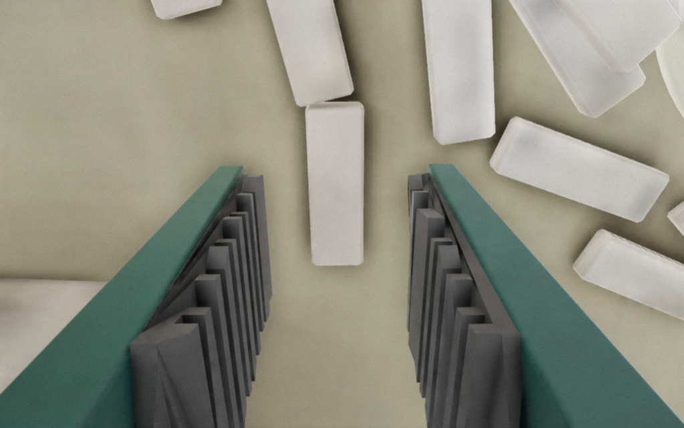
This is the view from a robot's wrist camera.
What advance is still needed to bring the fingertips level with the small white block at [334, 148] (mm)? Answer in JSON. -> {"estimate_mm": 11}
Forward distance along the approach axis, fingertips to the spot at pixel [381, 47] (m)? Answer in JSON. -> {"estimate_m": 0.016}
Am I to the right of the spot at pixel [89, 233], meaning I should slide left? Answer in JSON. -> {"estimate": true}
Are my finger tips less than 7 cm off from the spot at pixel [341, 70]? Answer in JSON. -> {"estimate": true}
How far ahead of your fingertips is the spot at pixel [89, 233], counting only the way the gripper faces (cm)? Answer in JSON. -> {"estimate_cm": 1.6}
